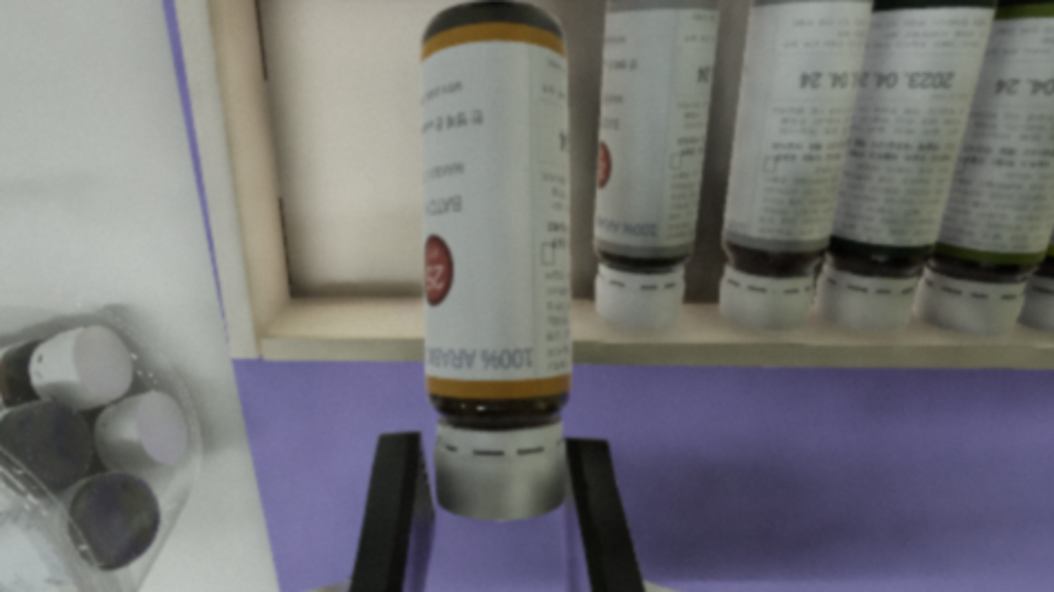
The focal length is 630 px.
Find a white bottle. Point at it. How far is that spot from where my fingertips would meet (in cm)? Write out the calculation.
Where the fingertips would meet: at (500, 477), depth: about 10.8 cm
White bottle: at (489, 302), depth: about 9.2 cm
Forward = object depth - fingertip depth = 9.2 - 10.8 = -1.6 cm
Right of the fingertips: about -0.2 cm
Down from the fingertips: about -3.0 cm
Distance = sqrt(forward^2 + right^2 + down^2) = sqrt((-1.6)^2 + (-0.2)^2 + (-3.0)^2) = 3.4 cm
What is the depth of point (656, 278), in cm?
14.9
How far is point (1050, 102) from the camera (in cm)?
13.3
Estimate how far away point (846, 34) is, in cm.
12.9
